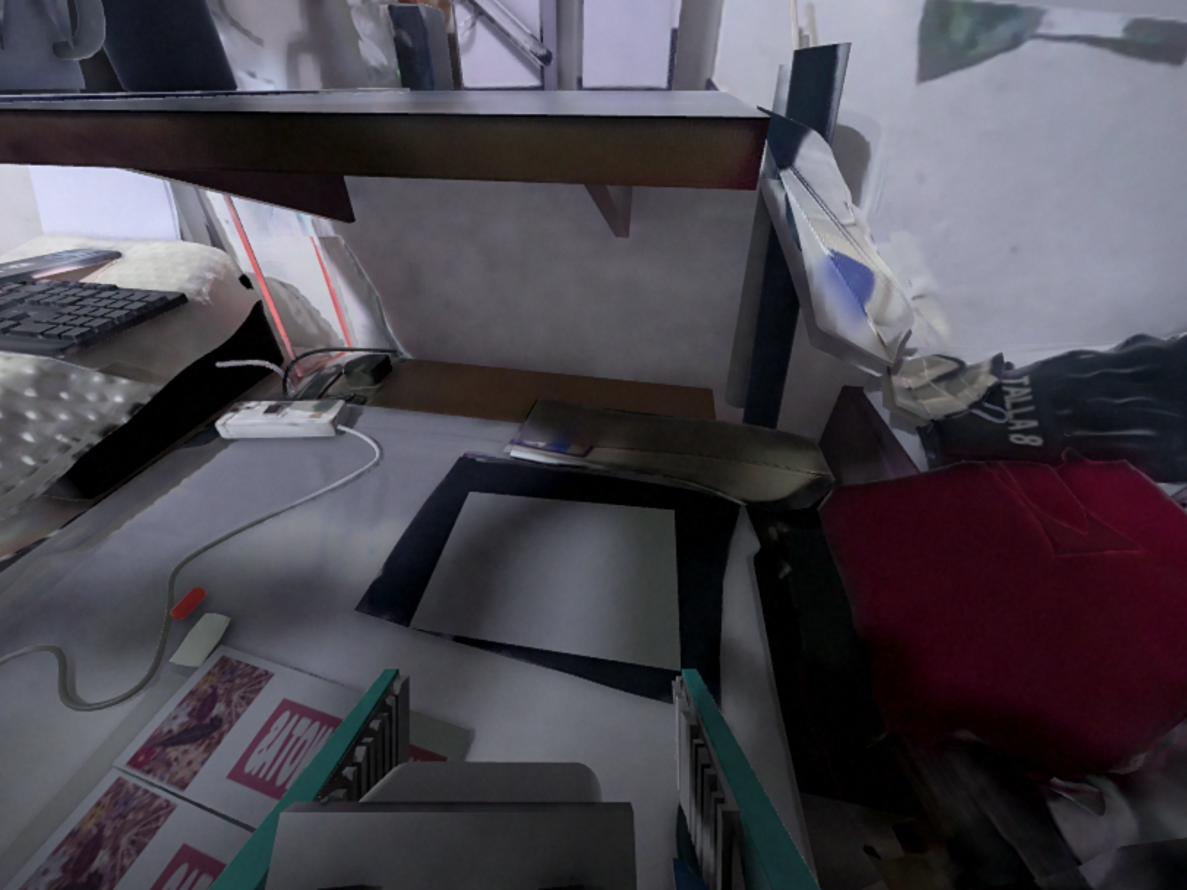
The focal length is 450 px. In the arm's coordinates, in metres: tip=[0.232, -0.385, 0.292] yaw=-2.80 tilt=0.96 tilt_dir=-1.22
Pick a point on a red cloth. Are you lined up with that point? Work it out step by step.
Red cloth: at (962, 611)
Spot straight below the gripper: (556, 868)
Gap right in the picture ≈ 0.271 m
Gap up in the picture ≈ 0.114 m
Picture right, in the arm's axes = (cos(yaw), sin(yaw)) = (cos(-2.80), sin(-2.80)) = (-0.942, -0.335)
Picture up, in the arm's axes = (-sin(yaw), cos(yaw)) = (0.335, -0.942)
Move = gap right · picture right + gap up · picture up = 0.271 · (-0.942, -0.335) + 0.114 · (0.335, -0.942) = (-0.217, -0.198) m
Goal = tip + move = (0.232, -0.385) + (-0.217, -0.198) = (0.015, -0.583) m
Distance to move = √((-0.217)² + (-0.198)²) = 0.294 m
Lined up (within 0.02 m)? 0.294 ≥ 0.02, so no
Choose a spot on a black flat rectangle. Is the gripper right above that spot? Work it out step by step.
Black flat rectangle: at (694, 564)
Spot straight below the gripper: (556, 868)
Gap right in the picture ≈ 0.117 m
Gap up in the picture ≈ 0.192 m
Picture right, in the arm's axes = (cos(yaw), sin(yaw)) = (cos(-2.80), sin(-2.80)) = (-0.942, -0.335)
Picture up, in the arm's axes = (-sin(yaw), cos(yaw)) = (0.335, -0.942)
Move = gap right · picture right + gap up · picture up = 0.117 · (-0.942, -0.335) + 0.192 · (0.335, -0.942) = (-0.046, -0.220) m
Goal = tip + move = (0.232, -0.385) + (-0.046, -0.220) = (0.186, -0.605) m
Distance to move = √((-0.046)² + (-0.220)²) = 0.225 m
Lined up (within 0.02 m)? 0.225 ≥ 0.02, so no
